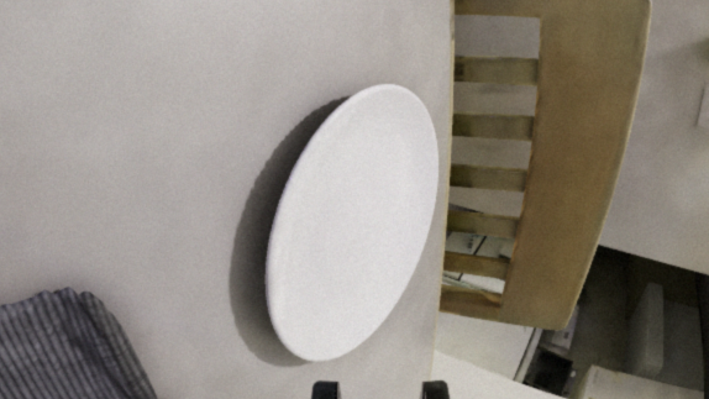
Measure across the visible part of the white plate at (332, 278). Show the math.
Real size ≈ 13.2 cm
Edges: (301, 358), (403, 86)
Apparent size = √((403 - 301)² + (358 - 86)²) = 290 px
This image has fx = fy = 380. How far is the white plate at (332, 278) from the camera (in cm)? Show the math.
Distance from the camera = focal length × real size / apparent size = 380 × 13.2 / 290 = 17.3 cm
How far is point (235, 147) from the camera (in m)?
0.117
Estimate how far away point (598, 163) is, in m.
0.330
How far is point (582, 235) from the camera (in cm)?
37.4
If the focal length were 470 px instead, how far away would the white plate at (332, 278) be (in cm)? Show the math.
Distance from the camera = focal length × real size / apparent size = 470 × 13.2 / 290 = 21.4 cm
